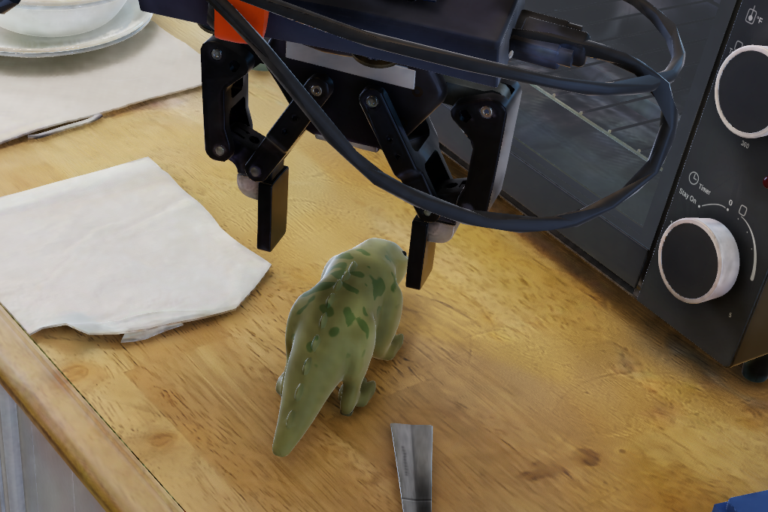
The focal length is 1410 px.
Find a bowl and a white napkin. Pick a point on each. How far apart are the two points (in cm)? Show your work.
Bowl: pixel (74, 19), depth ≈ 97.6 cm
White napkin: pixel (137, 275), depth ≈ 76.6 cm
Offset in the image plane ≈ 19.9 cm
Depth offset = 97.6 - 76.6 = 21.0 cm
Total distance = √(offset in the image plane² + depth offset²) = √(19.9² + 21.0²) = 28.9 cm
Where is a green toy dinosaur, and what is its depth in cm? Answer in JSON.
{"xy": [349, 330], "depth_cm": 66.0}
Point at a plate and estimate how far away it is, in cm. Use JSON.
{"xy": [69, 52], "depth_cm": 95.6}
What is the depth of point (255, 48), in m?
0.50
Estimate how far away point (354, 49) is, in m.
0.51
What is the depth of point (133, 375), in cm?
69.8
